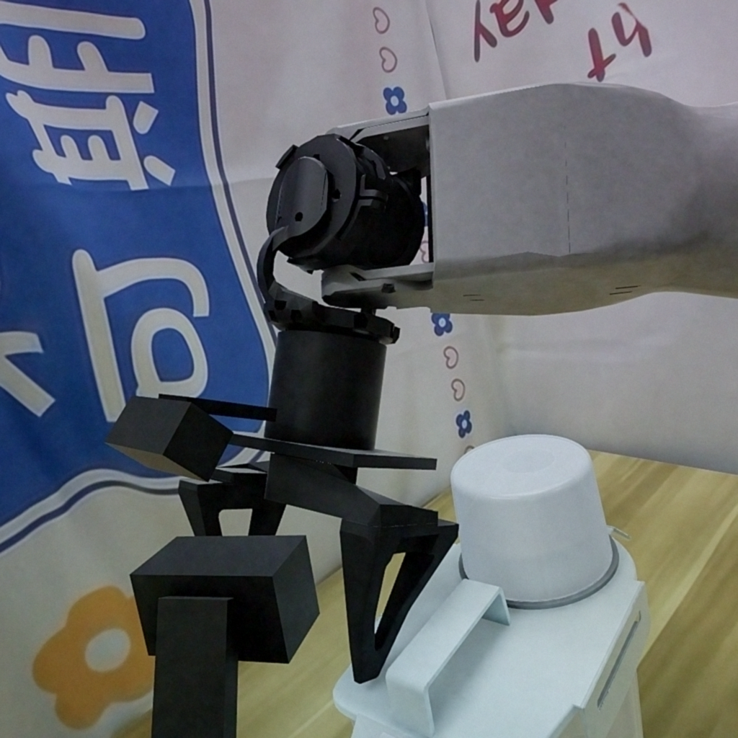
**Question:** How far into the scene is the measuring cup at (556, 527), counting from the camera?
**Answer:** about 296 mm

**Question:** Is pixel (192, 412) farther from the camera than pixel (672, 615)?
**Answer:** no

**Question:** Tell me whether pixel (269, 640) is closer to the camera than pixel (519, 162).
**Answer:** yes

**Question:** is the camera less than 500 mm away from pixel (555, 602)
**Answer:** yes

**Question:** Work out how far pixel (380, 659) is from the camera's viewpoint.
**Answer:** about 283 mm

